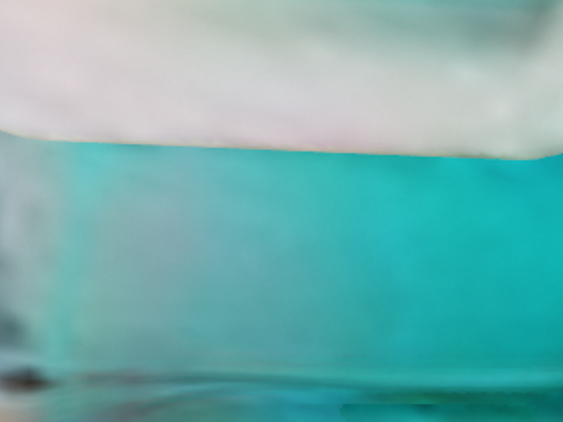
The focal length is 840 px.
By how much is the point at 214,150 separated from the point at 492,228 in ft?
0.095

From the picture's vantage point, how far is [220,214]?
0.085 meters

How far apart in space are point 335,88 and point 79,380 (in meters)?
0.047

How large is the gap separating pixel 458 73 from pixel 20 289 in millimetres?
49

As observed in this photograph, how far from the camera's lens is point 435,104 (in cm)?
7.7

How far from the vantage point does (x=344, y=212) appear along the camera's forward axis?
8.4 centimetres

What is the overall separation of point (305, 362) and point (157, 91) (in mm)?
36

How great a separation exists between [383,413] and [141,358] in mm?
38

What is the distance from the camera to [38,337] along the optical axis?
91 mm

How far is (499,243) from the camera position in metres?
0.085

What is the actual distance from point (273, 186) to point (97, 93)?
0.018 metres

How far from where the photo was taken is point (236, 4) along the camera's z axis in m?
0.074

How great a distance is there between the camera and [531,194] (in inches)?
3.28

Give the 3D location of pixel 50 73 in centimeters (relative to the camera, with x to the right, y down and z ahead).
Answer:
(-2.0, -1.2, 7.6)

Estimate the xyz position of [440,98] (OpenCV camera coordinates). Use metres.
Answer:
(0.015, -0.010, 0.077)

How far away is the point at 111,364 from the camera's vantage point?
95 mm

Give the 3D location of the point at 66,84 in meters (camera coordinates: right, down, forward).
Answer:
(-0.018, -0.011, 0.076)

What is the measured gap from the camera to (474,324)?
88 millimetres
